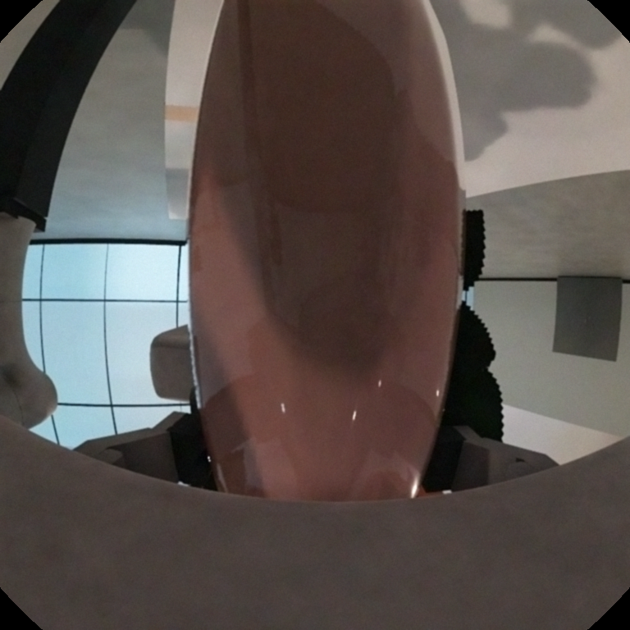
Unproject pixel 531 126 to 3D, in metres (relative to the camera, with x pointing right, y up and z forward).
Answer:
(0.185, 0.161, 0.158)

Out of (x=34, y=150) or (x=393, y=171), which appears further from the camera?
(x=34, y=150)

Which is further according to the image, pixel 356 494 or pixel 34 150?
pixel 34 150

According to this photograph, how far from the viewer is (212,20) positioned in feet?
0.306

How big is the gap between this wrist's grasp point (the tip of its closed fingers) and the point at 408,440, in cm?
4.1

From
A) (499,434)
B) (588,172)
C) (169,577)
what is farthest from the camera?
(588,172)

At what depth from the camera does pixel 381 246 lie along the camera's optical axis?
42mm

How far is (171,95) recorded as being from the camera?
16.1 centimetres

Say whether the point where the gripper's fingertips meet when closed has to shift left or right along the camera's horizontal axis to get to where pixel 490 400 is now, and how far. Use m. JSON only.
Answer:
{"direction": "right", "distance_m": 0.057}

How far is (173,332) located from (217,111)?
144 millimetres

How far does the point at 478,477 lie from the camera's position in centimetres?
6.0

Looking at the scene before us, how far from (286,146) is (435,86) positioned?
0.108ft

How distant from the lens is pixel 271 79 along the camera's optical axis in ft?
0.130

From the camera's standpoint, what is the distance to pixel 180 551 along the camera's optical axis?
22 millimetres

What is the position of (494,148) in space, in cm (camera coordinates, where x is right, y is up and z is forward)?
(17.8, 16.5, 21.3)

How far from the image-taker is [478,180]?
0.291 metres

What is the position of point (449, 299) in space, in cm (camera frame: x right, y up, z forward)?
(2.6, 0.3, 5.1)

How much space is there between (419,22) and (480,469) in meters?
0.109

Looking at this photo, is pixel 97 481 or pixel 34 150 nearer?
pixel 97 481

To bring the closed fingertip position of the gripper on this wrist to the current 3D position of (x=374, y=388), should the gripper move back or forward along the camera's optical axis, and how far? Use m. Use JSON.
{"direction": "back", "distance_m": 0.041}

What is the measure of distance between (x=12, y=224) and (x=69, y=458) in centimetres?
52.2

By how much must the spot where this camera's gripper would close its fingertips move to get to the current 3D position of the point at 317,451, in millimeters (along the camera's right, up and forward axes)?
(0, 17, -39)

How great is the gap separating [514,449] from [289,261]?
0.234ft

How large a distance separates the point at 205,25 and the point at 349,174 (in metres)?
0.171

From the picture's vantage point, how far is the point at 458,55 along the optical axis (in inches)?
4.36

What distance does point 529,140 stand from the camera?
179 millimetres

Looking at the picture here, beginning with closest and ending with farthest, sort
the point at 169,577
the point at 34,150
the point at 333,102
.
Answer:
the point at 169,577
the point at 333,102
the point at 34,150
